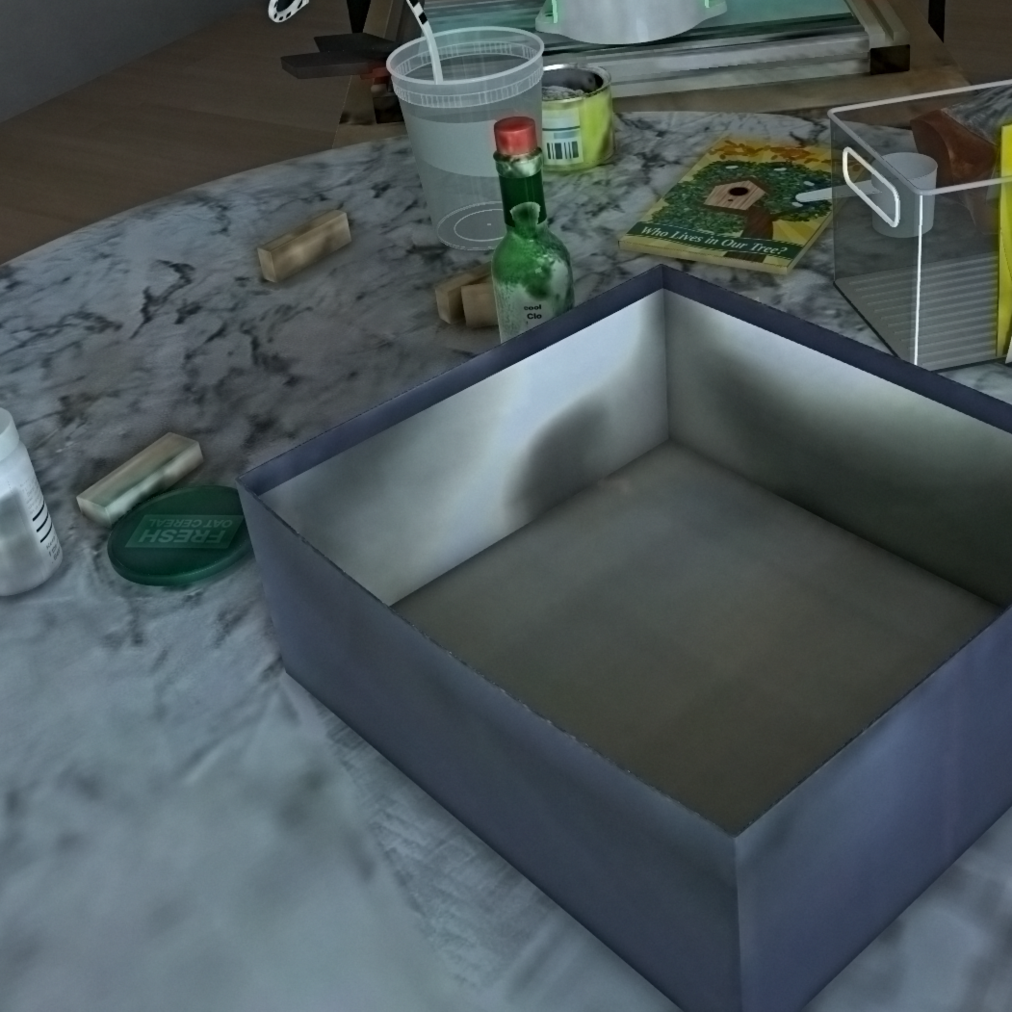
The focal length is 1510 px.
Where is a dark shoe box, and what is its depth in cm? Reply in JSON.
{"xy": [868, 606], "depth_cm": 74.1}
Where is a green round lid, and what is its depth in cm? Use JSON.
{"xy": [140, 543], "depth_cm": 83.5}
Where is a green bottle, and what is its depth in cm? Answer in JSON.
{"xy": [523, 295], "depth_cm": 88.3}
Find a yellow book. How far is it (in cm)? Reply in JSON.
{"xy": [715, 216], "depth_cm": 111.5}
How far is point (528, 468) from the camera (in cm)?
80.7
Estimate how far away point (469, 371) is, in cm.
75.2
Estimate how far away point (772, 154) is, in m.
1.201
